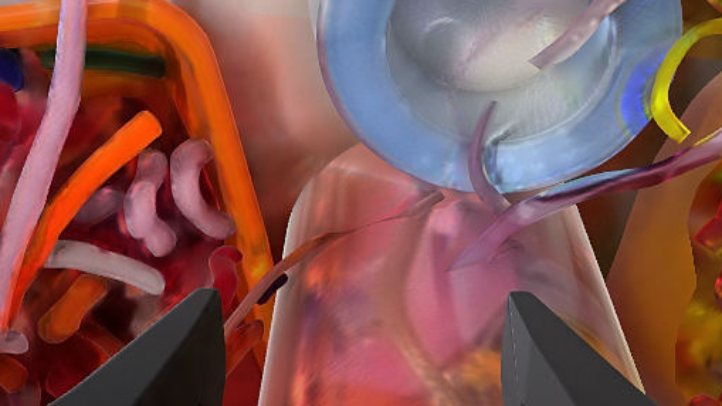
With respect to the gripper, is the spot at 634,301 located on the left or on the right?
Right.

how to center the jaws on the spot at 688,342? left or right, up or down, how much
Right: 3.1 in, down: 2.8 in.

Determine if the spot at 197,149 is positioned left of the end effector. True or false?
True.

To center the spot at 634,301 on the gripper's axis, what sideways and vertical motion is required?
Right: 2.9 in, down: 3.2 in.

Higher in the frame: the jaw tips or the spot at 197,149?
The spot at 197,149.

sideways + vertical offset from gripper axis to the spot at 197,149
Left: 1.9 in, down: 1.6 in.

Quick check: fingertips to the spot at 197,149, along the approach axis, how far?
4.7 in.

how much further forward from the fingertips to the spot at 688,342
2.9 in.

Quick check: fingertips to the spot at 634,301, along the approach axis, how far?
4.1 in.

